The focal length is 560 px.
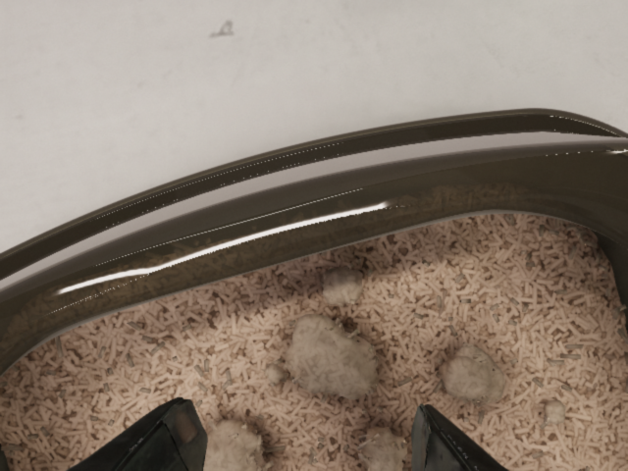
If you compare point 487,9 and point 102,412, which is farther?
point 487,9

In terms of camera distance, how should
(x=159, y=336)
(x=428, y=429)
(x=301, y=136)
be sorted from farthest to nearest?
1. (x=301, y=136)
2. (x=159, y=336)
3. (x=428, y=429)

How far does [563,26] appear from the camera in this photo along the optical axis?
24.2 cm

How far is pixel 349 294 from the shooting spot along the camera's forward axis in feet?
0.651

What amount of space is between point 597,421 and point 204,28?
22.3 cm

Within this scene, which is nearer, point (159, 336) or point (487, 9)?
point (159, 336)

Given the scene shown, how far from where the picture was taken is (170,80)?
0.797ft

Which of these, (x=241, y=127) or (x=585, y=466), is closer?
(x=585, y=466)

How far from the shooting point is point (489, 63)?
0.241 metres

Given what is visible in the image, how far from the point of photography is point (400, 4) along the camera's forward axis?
0.245 meters

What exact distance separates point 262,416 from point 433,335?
2.73 inches

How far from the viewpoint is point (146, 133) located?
9.45 inches

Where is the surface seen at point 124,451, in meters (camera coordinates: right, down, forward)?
(-0.031, 0.036, 0.093)

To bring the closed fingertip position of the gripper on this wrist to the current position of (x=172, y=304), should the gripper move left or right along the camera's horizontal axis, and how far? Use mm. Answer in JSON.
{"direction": "left", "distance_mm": 45}

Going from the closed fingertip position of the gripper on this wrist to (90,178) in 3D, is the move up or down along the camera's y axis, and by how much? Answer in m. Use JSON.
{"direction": "up", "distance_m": 0.058}

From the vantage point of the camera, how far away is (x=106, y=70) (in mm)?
244

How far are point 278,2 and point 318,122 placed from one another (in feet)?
0.187

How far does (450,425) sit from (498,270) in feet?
0.377

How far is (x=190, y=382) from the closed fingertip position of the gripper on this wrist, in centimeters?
9.1

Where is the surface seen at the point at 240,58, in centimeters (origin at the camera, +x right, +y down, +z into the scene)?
(-3.2, -7.7, 24.3)

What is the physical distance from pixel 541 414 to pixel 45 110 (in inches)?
9.27

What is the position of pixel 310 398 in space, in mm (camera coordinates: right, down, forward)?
(-1, 60, 205)

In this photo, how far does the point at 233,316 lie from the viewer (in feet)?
0.655

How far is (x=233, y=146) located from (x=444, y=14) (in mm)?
108

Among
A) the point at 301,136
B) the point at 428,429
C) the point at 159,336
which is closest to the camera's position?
the point at 428,429

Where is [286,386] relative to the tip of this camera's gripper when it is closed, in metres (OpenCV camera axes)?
(-0.007, 0.021, 0.082)

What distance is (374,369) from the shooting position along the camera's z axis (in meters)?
0.187
